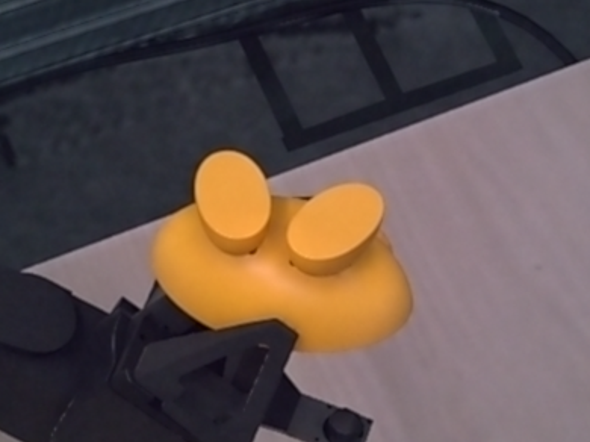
pixel [519, 218] rearward offset from pixel [215, 339] (m): 0.39
pixel [239, 202] to pixel [35, 109] straight line (m): 1.16
measured distance pixel [537, 205] to pixel [215, 339] (m): 0.44
nearer of pixel [537, 205] and pixel [239, 202]: pixel [239, 202]
depth reading for pixel [347, 73] (m): 2.81
